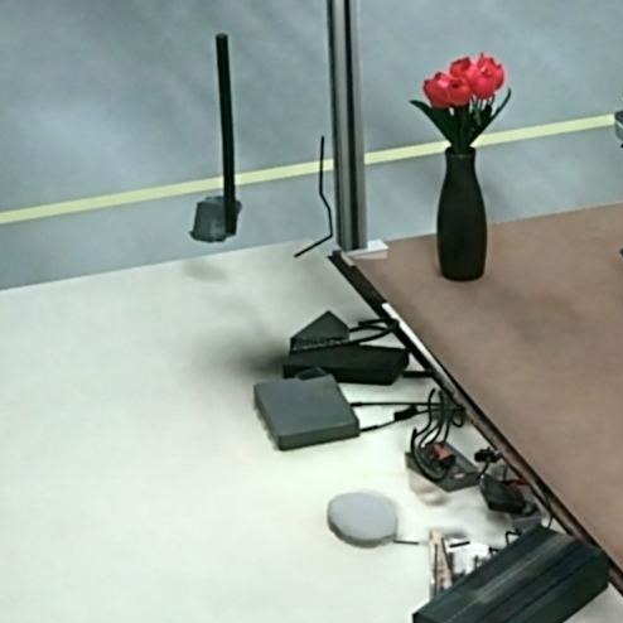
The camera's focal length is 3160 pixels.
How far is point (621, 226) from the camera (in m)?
4.930
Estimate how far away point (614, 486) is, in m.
4.192
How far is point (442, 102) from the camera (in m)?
4.668
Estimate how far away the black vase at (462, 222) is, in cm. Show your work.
Physical span ≈ 19.9 cm
Endpoints: (462, 155), (462, 282)
Apparent span = 282 - 155 = 127 px
Distance = focal length × physical span / apparent span = 3160 × 19.9 / 127 = 495.1 cm
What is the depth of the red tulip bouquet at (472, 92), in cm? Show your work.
Physical span ≈ 13.6 cm
Endpoints: (436, 126), (502, 66)
Apparent span = √((502 - 436)² + (126 - 66)²) = 89 px
Distance = focal length × physical span / apparent span = 3160 × 13.6 / 89 = 482.9 cm
